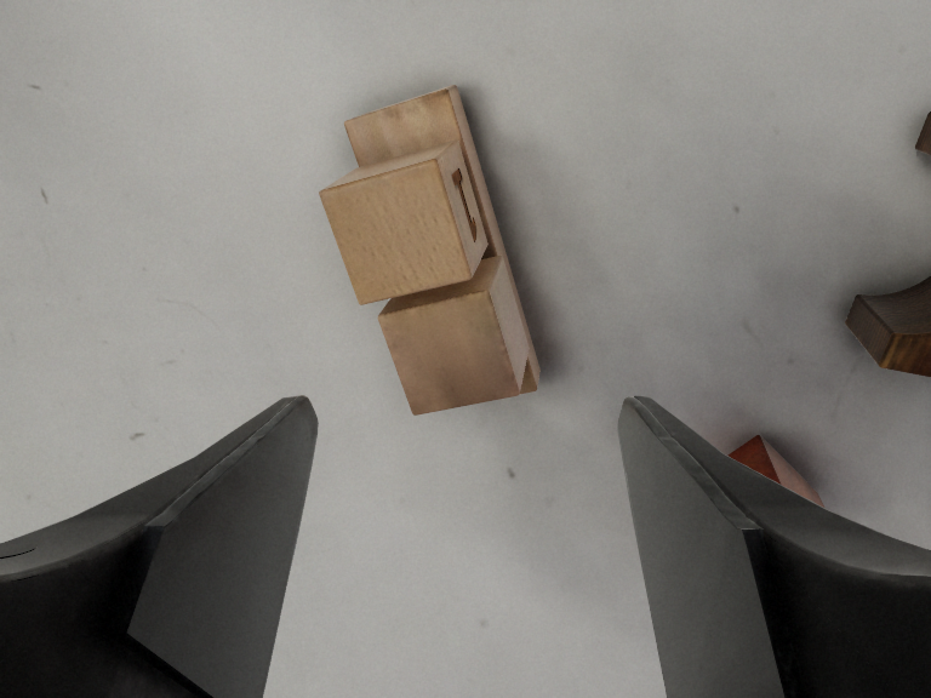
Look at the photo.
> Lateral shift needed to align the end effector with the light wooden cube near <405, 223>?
Left: 14 mm.
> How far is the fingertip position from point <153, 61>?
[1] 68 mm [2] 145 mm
[2] 145 mm
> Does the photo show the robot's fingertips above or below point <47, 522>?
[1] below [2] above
[2] above
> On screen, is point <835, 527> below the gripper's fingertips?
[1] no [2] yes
[2] yes
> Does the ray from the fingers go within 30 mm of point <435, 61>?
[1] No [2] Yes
[2] Yes
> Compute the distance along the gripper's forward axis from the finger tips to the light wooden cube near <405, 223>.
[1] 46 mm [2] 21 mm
[1] 46 mm
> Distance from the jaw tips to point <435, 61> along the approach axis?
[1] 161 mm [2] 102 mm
[2] 102 mm
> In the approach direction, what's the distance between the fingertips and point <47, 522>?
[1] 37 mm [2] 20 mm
[1] 37 mm
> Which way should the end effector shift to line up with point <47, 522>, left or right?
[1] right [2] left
[2] left
